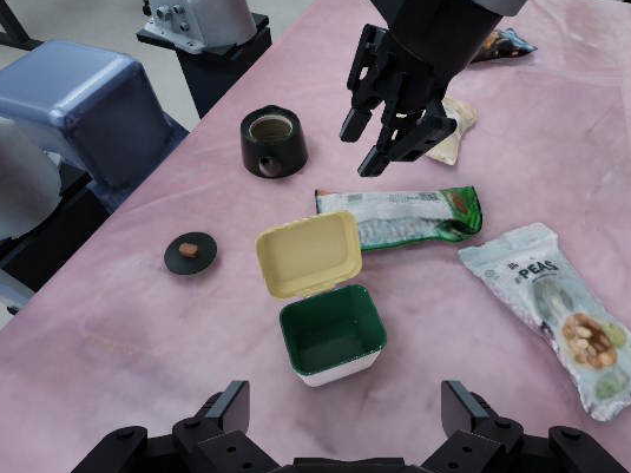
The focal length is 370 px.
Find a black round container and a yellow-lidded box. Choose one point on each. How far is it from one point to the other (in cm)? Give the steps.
Black round container: pixel (278, 157), depth ≈ 49.0 cm
Yellow-lidded box: pixel (329, 327), depth ≈ 38.9 cm
Gap in the image plane ≈ 21.4 cm
Depth gap = 49.0 - 38.9 = 10.1 cm
Distance = √(gap in the image plane² + depth gap²) = √(21.4² + 10.1²) = 23.7 cm
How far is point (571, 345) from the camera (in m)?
0.349
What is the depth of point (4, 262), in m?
0.440
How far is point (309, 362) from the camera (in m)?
0.368
